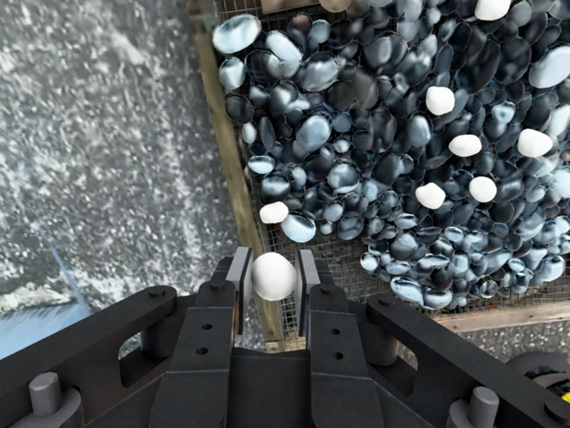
For pixel column 399, row 326 and pixel column 65, row 318, whose distance to the camera is larger?
A) pixel column 65, row 318
B) pixel column 399, row 326
A

So how far away from us is pixel column 0, row 416 in this picture?
A) 2.5 centimeters
B) 4.0 centimeters
C) 6.5 centimeters
D) 10.7 centimeters
C

If I'm looking through this camera, how far away is pixel column 485, row 279?
A) 86.8 centimeters
B) 41.4 centimeters
C) 19.8 centimeters
D) 9.4 centimeters
B

Which is the more distant of pixel column 15, row 214 and pixel column 266, row 207?
A) pixel column 15, row 214
B) pixel column 266, row 207
A

Compute the norm of the vector from pixel column 15, row 214 to pixel column 399, row 326.
A) 44.3 centimeters
B) 65.4 centimeters
C) 142.6 centimeters
D) 96.6 centimeters
A

Determine the distance from pixel column 370, row 233 to pixel column 65, row 318.
A) 37.3 centimeters
B) 128.9 centimeters
C) 239.6 centimeters
D) 69.3 centimeters
A

